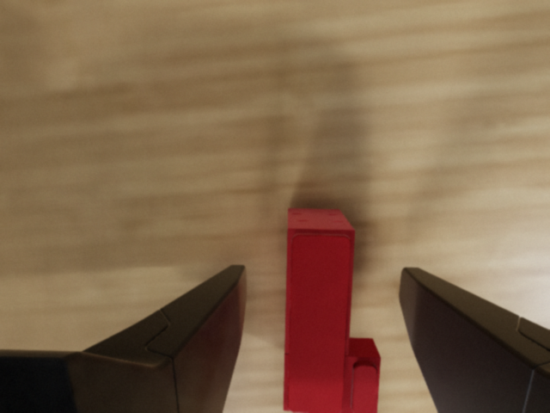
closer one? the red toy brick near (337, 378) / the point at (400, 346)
The red toy brick near (337, 378).
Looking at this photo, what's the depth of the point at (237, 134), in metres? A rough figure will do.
About 0.12 m.
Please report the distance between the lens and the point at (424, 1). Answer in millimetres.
About 109 mm.
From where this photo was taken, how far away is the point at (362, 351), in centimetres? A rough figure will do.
About 10 cm.
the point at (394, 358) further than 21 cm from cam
No.
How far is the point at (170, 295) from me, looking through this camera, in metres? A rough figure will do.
About 0.13 m.
